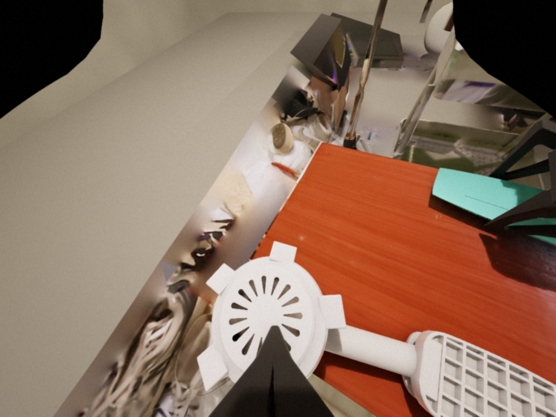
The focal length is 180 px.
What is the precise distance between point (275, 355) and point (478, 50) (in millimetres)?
97

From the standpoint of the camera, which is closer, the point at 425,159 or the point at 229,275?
the point at 229,275

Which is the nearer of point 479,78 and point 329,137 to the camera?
point 479,78

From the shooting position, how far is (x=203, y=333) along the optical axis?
352 millimetres

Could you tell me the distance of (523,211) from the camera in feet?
0.573

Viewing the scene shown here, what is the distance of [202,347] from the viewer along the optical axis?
0.340 meters

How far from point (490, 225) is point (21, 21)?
340 mm

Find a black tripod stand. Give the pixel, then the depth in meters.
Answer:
[349, 138], 0.643 meters

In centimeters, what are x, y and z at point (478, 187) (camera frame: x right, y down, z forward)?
(28.0, -2.9, 24.9)

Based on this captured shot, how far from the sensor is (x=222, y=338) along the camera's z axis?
0.416 feet

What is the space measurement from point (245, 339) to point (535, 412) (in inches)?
8.38

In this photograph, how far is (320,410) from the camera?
50 mm

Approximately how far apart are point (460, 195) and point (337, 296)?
25.5 centimetres

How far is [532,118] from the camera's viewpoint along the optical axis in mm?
717

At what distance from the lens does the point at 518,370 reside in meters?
0.141

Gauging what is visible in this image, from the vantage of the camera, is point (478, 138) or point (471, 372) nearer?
point (471, 372)

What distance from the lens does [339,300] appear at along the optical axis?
13.3cm

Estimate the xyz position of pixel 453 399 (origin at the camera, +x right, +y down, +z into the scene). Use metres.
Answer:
(0.132, 0.144, 0.135)
